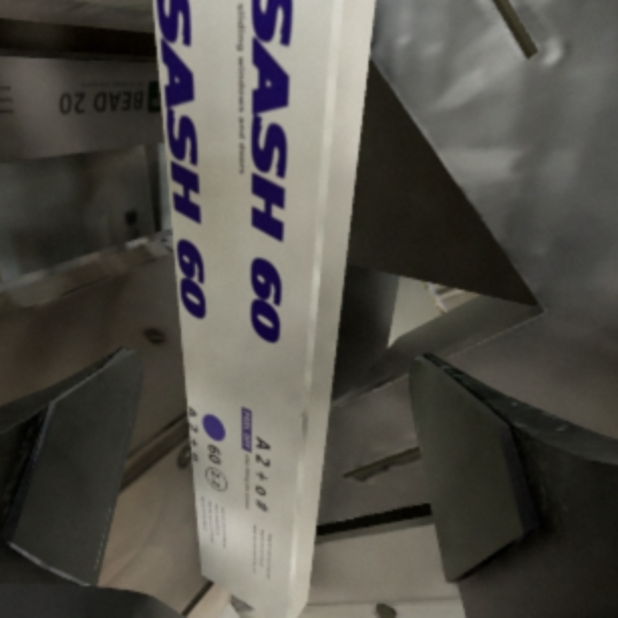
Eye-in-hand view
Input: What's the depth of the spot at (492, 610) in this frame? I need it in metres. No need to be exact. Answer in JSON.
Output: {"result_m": 0.10}
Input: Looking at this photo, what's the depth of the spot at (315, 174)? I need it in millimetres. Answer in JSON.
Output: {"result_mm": 131}
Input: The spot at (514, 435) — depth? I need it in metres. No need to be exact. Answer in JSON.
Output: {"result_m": 0.09}
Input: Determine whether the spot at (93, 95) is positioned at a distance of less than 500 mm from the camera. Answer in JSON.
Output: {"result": true}
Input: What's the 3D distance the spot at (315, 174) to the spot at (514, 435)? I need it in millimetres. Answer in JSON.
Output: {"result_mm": 80}
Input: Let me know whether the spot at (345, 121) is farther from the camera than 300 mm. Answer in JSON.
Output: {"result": false}
